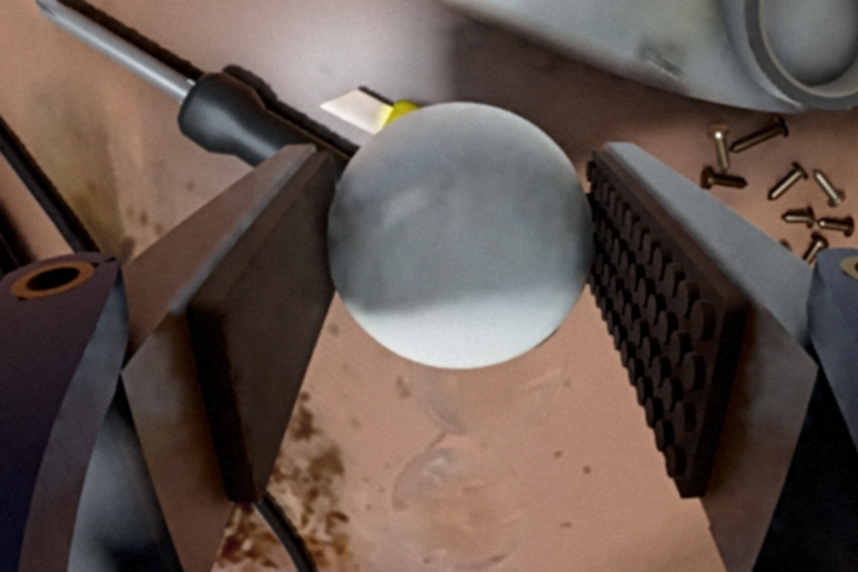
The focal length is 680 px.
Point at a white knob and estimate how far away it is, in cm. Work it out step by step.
Position in the image: (432, 277)
Edges: (460, 102), (460, 368)
Apparent size = 368 - 102 = 266 px
True size ≈ 3.7 cm
Depth = focal length × true size / apparent size = 680 × 3.7 / 266 = 9.5 cm
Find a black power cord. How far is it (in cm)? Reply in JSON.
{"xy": [5, 146], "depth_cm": 18.1}
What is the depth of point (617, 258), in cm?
7.8
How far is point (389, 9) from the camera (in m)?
0.166
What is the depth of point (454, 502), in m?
0.229
